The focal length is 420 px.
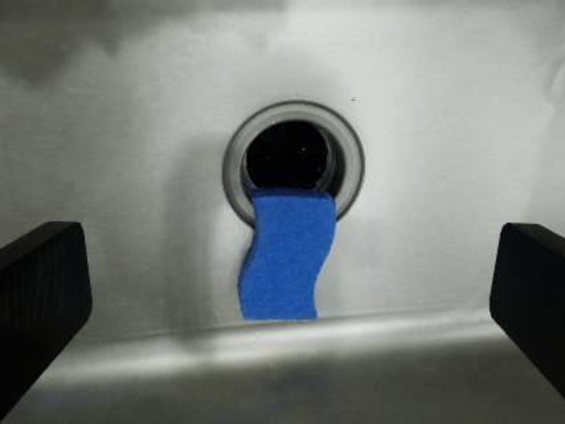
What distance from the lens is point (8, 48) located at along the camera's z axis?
0.281 m

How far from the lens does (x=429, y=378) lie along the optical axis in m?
0.391

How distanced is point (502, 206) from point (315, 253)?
0.176 meters

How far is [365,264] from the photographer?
38.8cm

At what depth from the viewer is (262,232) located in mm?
340

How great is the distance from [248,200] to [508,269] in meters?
0.286

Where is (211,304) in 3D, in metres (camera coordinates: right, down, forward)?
(-0.065, 0.084, 0.381)

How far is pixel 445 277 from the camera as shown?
1.313 feet

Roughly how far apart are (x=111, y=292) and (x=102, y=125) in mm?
146

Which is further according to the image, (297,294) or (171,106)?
(297,294)

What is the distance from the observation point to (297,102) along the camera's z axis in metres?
0.330

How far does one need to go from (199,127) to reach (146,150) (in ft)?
0.147

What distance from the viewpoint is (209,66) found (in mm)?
305

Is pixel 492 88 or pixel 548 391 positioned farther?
pixel 548 391

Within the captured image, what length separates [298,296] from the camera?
0.362 meters

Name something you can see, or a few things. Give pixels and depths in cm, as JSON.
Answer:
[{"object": "blue sponge", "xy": [282, 281], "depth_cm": 35.4}]

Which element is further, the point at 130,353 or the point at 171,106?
the point at 130,353

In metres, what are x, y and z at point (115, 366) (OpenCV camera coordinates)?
(-0.153, 0.142, 0.383)
